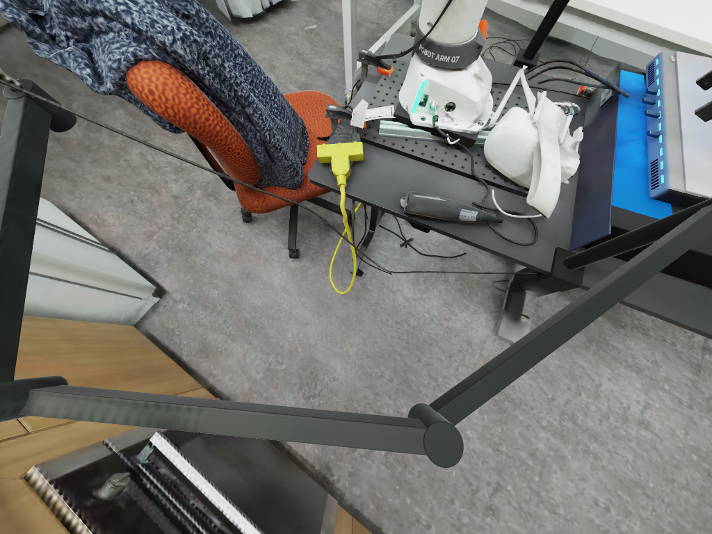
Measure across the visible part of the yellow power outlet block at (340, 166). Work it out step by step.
Real span ≈ 10.3 cm
Edge pixels: (339, 142), (342, 184)
Apparent span = sqrt((342 - 339)^2 + (184 - 142)^2) = 42 px
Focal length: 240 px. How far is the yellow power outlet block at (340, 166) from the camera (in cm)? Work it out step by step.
Depth = focal length * real span / apparent span = 240 * 10.3 / 42 = 58.9 cm
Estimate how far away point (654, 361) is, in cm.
116.0
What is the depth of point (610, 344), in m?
1.18
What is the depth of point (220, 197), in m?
1.45
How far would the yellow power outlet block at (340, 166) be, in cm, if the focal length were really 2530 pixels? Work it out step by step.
Depth = focal length * real span / apparent span = 2530 * 10.3 / 42 = 620.5 cm
